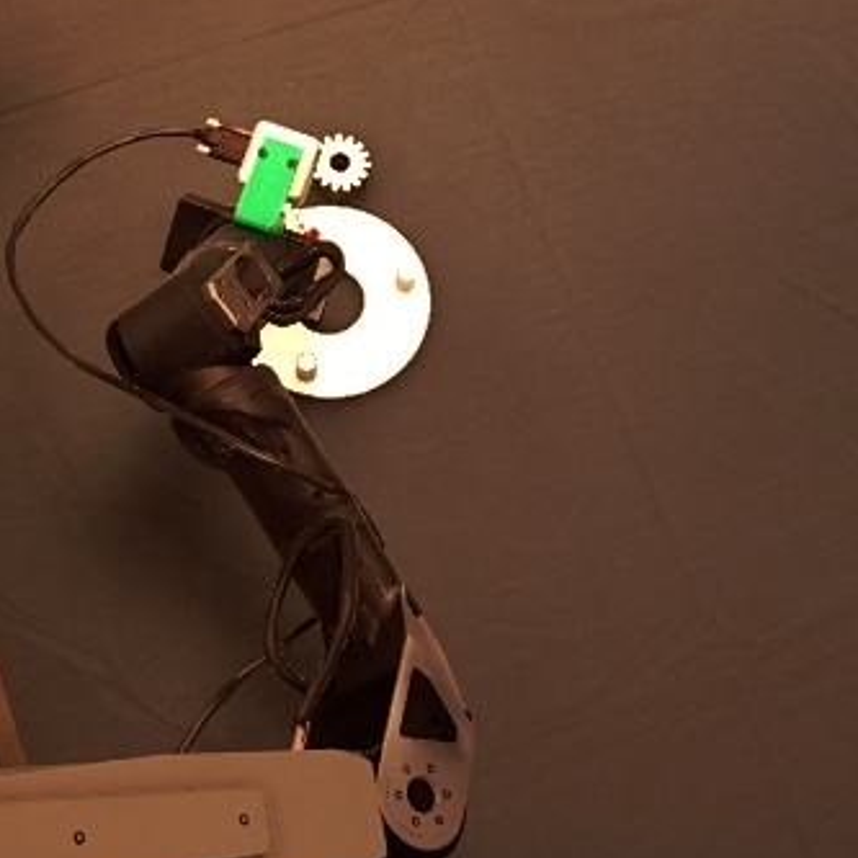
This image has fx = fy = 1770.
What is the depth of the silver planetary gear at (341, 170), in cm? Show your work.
Actual size ≈ 4.8 cm
Opposite edges: (334, 203), (350, 136)
Size in the image = √((350 − 334)² + (203 − 136)²) = 69 px
Distance from the camera = focal length × actual size ÷ size in the image = 1770 × 4.8 ÷ 69 = 123.1 cm
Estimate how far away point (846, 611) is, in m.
1.22
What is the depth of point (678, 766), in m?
1.17
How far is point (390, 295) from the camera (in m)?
1.23
